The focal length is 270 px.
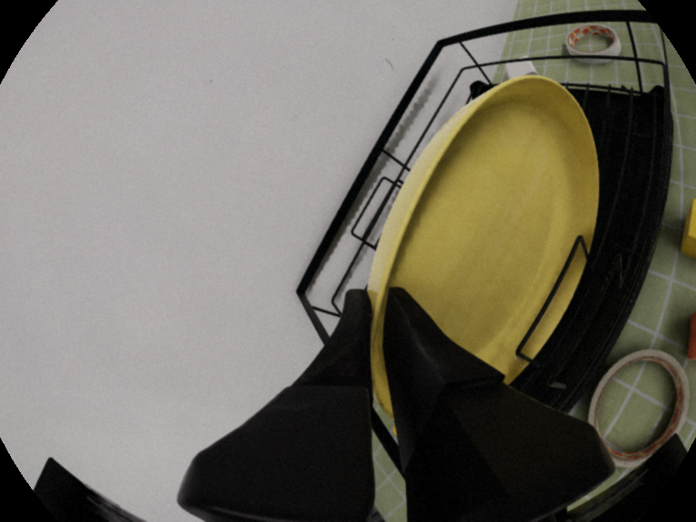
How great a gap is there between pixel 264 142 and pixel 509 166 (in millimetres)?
257

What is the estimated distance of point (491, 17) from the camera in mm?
359

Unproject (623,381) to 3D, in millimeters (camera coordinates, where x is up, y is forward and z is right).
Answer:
(-96, 117, 220)

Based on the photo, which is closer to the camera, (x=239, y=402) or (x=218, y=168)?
(x=218, y=168)

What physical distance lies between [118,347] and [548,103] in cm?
46.1

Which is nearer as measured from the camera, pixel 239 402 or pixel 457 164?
pixel 457 164

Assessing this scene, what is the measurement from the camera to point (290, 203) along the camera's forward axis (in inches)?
12.14

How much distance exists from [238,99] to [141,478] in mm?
679

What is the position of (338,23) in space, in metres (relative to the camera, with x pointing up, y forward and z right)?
(0.313, 0.256, -0.013)

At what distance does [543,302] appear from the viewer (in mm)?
164

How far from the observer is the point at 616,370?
11.7cm

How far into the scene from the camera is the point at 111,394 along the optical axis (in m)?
0.247

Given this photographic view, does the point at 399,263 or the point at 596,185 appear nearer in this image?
the point at 399,263

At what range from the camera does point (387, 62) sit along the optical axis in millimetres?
304

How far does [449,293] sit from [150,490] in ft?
2.263

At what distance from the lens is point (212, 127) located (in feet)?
0.788

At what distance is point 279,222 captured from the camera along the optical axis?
0.309m
